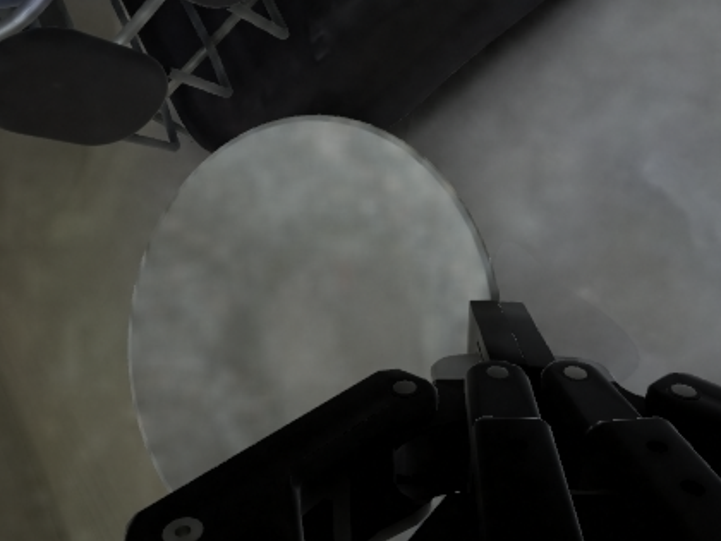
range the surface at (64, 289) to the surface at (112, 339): 2.0 in.
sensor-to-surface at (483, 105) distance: 9.8 in.
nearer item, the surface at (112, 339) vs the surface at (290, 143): The surface at (290, 143).
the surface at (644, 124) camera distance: 8.6 in.
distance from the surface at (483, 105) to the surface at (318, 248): 3.3 in.
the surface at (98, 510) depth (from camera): 13.2 in.
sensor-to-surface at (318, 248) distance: 9.0 in.
